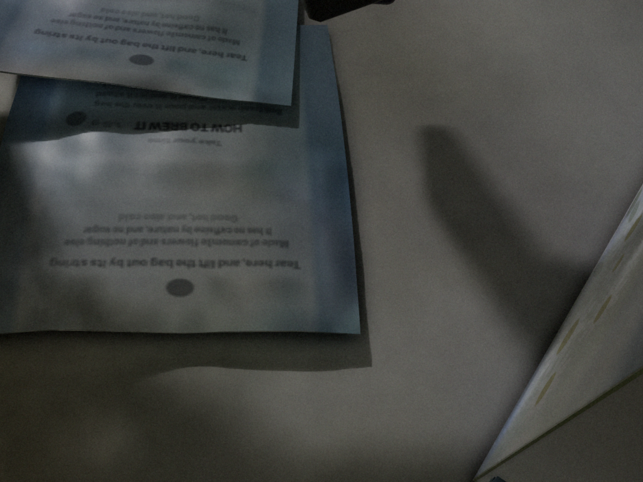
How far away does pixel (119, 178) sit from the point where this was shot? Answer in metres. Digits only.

0.136

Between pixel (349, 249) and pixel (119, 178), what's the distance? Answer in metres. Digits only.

0.047

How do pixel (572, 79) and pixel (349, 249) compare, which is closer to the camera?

pixel (349, 249)

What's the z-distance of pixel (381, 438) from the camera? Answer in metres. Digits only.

0.123

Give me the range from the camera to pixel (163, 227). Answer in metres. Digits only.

0.132

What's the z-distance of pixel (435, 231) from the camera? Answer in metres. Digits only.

0.142

